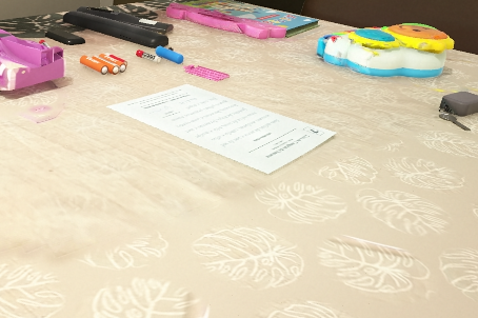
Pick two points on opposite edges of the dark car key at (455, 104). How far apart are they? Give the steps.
Real span: about 4.6 cm
Edges: (442, 98), (473, 113)
Apparent span = sqrt((473 - 442)^2 + (113 - 98)^2) = 34 px
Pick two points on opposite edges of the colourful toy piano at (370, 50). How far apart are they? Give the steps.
Real span: about 20.0 cm
Edges: (316, 50), (445, 50)
Apparent span = 445 - 316 = 129 px
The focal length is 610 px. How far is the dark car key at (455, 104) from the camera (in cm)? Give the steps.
Depth = focal length * real span / apparent span = 610 * 4.6 / 34 = 82.5 cm
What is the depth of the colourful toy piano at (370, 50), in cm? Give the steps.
Depth = focal length * real span / apparent span = 610 * 20.0 / 129 = 94.6 cm
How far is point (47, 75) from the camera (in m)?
0.72
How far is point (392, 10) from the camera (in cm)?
148.2
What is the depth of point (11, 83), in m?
0.68
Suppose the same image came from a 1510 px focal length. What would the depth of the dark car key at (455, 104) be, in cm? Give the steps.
Depth = focal length * real span / apparent span = 1510 * 4.6 / 34 = 204.3 cm
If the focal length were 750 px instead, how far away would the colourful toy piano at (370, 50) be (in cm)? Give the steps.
Depth = focal length * real span / apparent span = 750 * 20.0 / 129 = 116.3 cm
